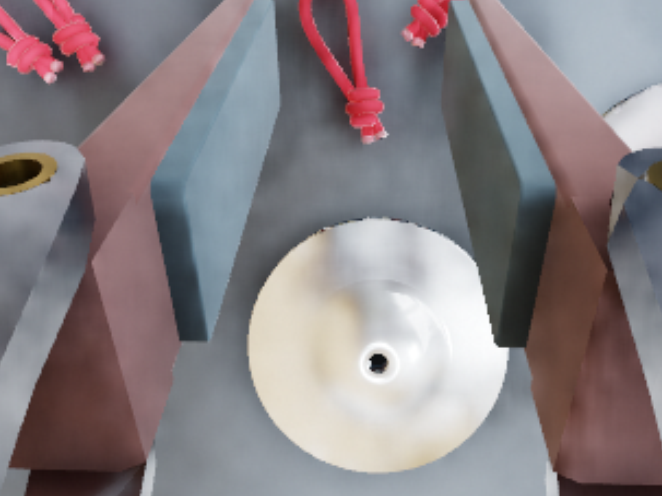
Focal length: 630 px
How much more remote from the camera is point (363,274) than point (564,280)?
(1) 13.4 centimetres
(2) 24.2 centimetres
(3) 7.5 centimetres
(3)
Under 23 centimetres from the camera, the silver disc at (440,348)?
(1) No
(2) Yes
(2)
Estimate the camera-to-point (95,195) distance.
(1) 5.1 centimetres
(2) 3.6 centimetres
(1)
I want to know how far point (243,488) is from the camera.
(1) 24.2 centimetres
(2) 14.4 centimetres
(2)
